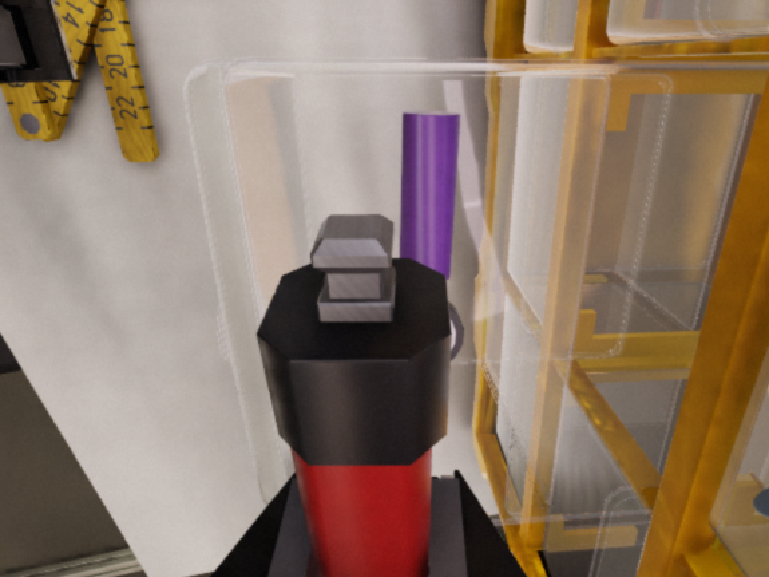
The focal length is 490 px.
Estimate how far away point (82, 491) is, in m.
1.142
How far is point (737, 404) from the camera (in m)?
0.110
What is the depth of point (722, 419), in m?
0.112
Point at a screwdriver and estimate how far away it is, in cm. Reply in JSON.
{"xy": [389, 380], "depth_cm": 5.5}
